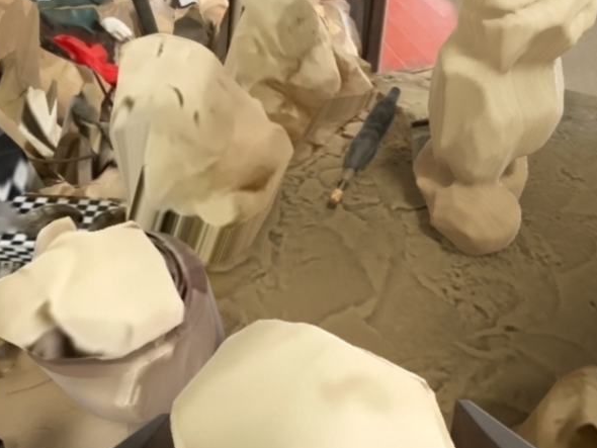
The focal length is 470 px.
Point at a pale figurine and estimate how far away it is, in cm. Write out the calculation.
Pixel: (464, 174)
Edge pixels: (430, 88), (553, 131)
Size in pixels = sqrt((553 - 430)^2 + (131 - 88)^2) = 130 px
Real size: about 8.0 cm
Depth = focal length * real size / size in pixels = 470 * 8.0 / 130 = 28.9 cm
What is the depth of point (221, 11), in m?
0.75
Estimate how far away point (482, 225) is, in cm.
30.5
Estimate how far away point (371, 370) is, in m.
0.08
